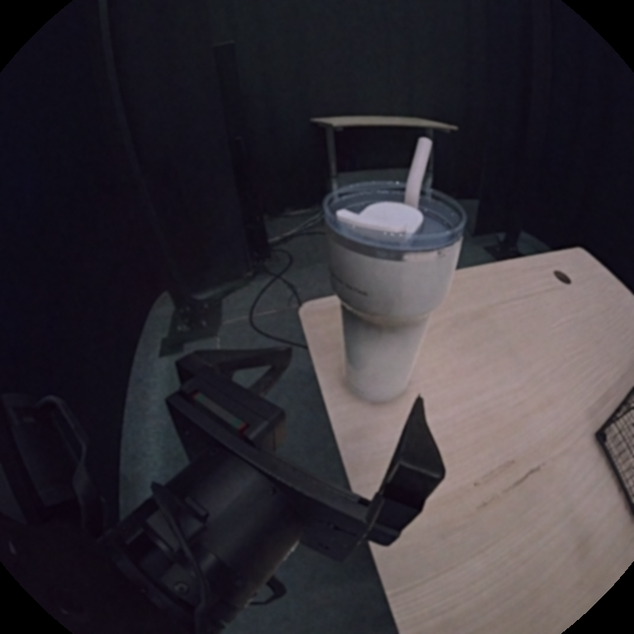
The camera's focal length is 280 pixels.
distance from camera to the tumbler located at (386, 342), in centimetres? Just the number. 21.2
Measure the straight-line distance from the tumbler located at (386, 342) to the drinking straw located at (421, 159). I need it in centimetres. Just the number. 14.7
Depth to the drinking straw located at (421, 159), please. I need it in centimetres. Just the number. 17.7
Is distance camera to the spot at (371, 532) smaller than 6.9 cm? No
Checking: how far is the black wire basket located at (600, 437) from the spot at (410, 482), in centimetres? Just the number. 34.5
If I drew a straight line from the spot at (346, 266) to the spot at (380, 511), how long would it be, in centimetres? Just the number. 13.9
